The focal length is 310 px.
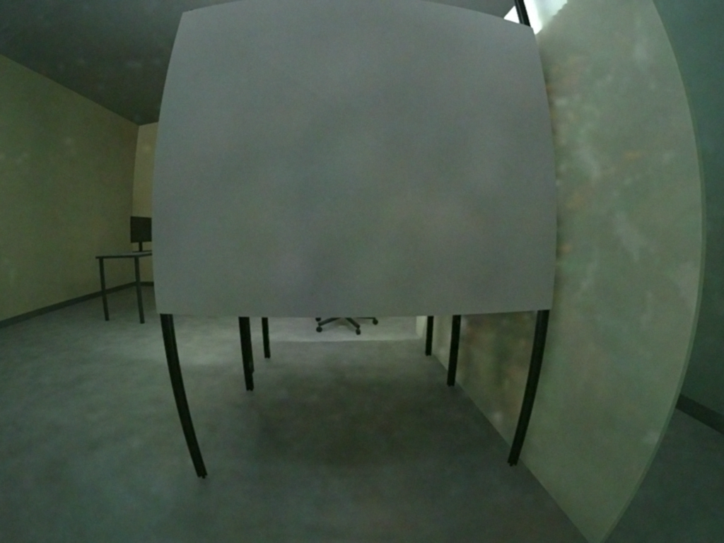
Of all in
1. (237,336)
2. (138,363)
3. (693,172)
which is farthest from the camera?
(237,336)

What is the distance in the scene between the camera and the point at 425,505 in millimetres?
836

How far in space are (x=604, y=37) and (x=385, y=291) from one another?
100.9cm

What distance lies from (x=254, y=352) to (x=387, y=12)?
2.276 metres

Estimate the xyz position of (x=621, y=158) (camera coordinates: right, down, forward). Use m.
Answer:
(0.685, -0.298, 0.587)

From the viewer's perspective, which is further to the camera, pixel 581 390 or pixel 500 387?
pixel 500 387

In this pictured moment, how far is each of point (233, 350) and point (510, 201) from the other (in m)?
2.198

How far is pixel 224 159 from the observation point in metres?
0.773

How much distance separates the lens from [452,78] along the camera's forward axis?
0.792 meters

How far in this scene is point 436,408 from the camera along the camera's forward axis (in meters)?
1.500

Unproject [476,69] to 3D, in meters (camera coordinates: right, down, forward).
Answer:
(0.358, -0.633, 0.793)

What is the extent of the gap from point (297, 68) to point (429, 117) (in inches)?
16.07

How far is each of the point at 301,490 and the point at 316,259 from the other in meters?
0.825

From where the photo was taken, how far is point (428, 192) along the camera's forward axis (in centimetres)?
82.6

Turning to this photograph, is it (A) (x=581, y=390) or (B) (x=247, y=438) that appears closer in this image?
(A) (x=581, y=390)

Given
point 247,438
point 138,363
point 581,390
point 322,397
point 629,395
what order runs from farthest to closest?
1. point 138,363
2. point 322,397
3. point 247,438
4. point 581,390
5. point 629,395

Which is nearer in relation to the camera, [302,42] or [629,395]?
[629,395]

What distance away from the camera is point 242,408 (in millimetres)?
1450

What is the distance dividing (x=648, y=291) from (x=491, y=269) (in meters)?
0.463

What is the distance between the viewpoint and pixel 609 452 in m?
0.573

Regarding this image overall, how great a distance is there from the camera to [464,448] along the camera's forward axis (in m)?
1.142

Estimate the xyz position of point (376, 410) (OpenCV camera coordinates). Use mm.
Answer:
(75, 716, 1501)

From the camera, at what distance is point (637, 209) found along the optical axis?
1.823ft
